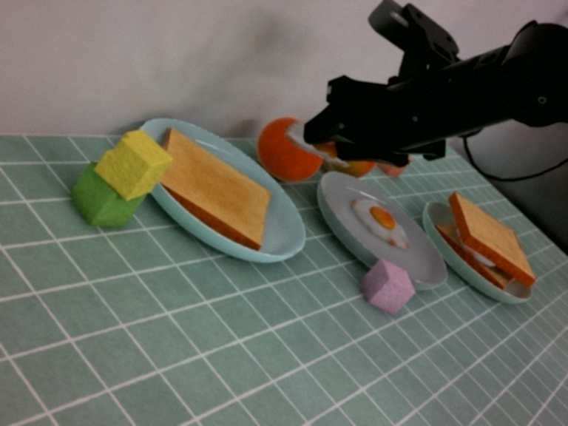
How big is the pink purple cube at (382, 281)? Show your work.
Physical size ≈ 4.8 cm
Endpoints: (369, 270), (405, 303)
Size in the image = √((405 - 369)² + (303 - 270)²) = 49 px
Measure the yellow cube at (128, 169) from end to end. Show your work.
Physical size ≈ 4.7 cm
Endpoints: (113, 187), (155, 142)
Size in the image = √((155 - 113)² + (187 - 142)²) = 62 px
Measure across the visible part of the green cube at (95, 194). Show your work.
Physical size ≈ 4.7 cm
Endpoints: (77, 182), (130, 218)
Size in the image = √((130 - 77)² + (218 - 182)²) = 64 px
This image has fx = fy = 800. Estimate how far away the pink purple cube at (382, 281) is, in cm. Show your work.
Distance = focal length × physical size / size in the image = 800 × 4.8 / 49 = 78.4 cm
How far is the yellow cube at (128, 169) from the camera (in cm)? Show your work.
Distance = focal length × physical size / size in the image = 800 × 4.7 / 62 = 60.6 cm
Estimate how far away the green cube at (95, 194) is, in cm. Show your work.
Distance = focal length × physical size / size in the image = 800 × 4.7 / 64 = 58.8 cm
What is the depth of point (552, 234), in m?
1.50
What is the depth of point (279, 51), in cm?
82.7
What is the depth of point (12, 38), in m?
0.55
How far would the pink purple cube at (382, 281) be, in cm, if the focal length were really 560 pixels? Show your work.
Distance = focal length × physical size / size in the image = 560 × 4.8 / 49 = 54.9 cm
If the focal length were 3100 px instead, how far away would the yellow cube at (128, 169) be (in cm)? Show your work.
Distance = focal length × physical size / size in the image = 3100 × 4.7 / 62 = 235.0 cm
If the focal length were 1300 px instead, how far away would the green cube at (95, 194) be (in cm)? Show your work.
Distance = focal length × physical size / size in the image = 1300 × 4.7 / 64 = 95.5 cm
